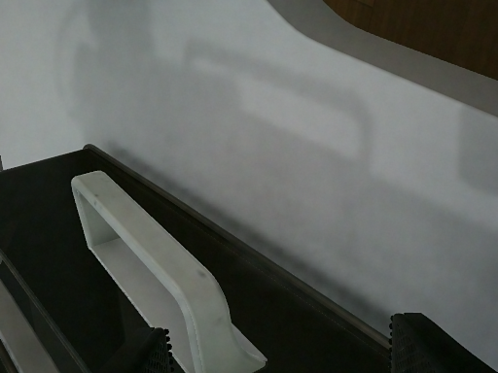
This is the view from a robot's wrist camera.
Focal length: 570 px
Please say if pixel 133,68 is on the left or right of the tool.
left
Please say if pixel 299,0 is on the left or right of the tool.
right
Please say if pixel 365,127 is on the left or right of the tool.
right
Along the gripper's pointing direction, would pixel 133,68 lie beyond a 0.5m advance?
no
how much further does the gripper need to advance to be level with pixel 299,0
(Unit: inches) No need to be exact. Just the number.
5
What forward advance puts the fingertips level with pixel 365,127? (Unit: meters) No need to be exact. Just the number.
0.08
